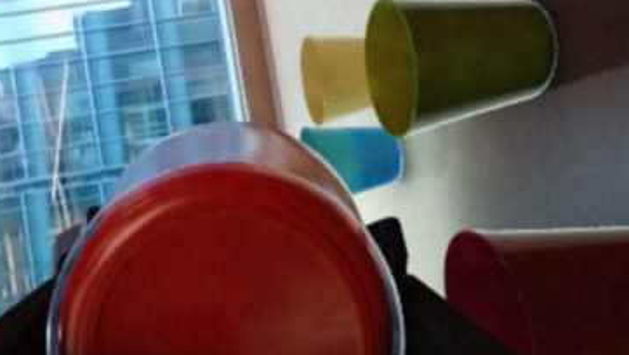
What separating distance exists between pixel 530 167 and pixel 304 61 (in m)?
0.24

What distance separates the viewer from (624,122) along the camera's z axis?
11.94 inches

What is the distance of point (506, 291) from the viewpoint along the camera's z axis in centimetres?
32.1

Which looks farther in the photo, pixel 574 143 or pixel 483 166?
pixel 483 166

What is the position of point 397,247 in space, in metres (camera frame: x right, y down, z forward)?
(0.024, 0.021, 0.190)

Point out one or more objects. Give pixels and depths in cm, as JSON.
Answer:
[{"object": "green cup", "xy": [412, 66], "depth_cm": 38.3}]

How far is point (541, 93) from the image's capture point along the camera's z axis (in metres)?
0.36

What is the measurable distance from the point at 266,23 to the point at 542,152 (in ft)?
2.84

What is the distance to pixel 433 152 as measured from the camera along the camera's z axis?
51.4 cm

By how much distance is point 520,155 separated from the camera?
39.2cm

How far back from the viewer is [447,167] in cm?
49.4

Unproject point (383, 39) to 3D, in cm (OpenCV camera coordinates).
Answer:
(4.0, -8.2, 37.4)

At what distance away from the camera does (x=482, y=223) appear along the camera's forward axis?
1.489 ft

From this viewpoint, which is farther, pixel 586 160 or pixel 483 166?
pixel 483 166

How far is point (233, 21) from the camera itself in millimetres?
1215

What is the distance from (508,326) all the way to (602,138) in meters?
0.10

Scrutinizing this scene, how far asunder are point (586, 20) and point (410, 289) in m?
0.26

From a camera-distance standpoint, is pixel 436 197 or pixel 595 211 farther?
pixel 436 197
